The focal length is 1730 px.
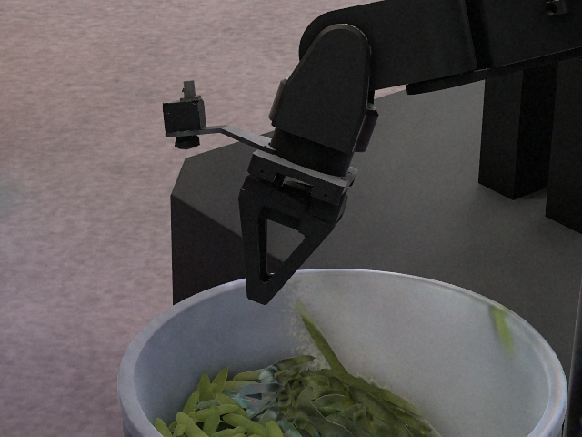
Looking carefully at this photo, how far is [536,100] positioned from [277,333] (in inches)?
18.46

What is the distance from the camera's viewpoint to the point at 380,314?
4.411 ft

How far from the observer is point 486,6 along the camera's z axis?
3.782 ft

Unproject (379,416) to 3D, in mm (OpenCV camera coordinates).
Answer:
(69, 153, 1335)

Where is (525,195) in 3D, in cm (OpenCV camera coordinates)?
(23.5, -2.3, 173.0)

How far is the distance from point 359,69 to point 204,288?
2.055 feet

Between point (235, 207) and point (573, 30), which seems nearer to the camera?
point (573, 30)

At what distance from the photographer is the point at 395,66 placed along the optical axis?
1.141m

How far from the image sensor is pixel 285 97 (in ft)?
3.753

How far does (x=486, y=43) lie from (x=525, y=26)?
3.2cm

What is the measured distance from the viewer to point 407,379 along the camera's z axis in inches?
53.55

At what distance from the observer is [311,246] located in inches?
45.82

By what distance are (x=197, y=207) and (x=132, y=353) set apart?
484mm

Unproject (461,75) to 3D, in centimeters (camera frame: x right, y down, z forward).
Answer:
(11.4, -9.6, 115.3)

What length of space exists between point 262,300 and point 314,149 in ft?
0.371

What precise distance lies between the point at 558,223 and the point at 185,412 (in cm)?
52.4

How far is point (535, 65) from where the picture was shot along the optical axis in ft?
3.880

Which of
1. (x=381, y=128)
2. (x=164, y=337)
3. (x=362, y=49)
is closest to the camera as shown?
(x=362, y=49)

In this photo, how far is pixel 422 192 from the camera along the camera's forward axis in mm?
1734

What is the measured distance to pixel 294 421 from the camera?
1299mm

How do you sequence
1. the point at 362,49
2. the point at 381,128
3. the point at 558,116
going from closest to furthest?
1. the point at 362,49
2. the point at 558,116
3. the point at 381,128

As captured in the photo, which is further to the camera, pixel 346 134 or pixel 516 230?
pixel 516 230

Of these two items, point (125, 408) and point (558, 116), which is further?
point (558, 116)
